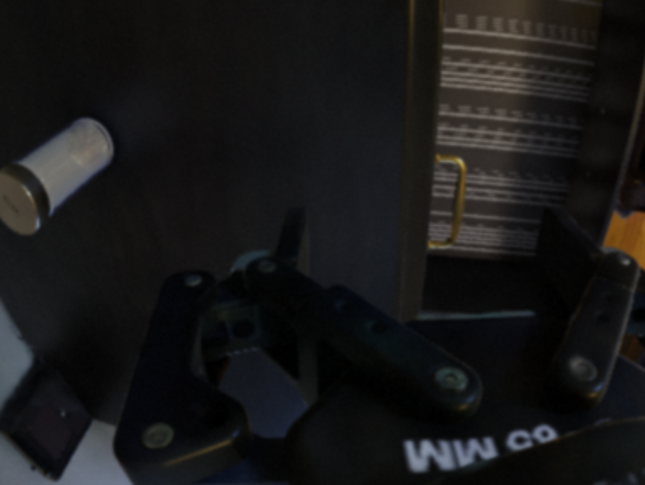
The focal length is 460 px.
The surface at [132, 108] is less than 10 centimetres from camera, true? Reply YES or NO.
NO

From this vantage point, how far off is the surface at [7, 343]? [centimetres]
49.4 centimetres

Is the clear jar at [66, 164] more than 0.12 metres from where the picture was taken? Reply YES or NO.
YES

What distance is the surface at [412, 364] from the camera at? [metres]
0.079 metres

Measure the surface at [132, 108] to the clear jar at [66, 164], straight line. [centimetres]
6.0 centimetres

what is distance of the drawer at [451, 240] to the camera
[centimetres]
44.5 centimetres

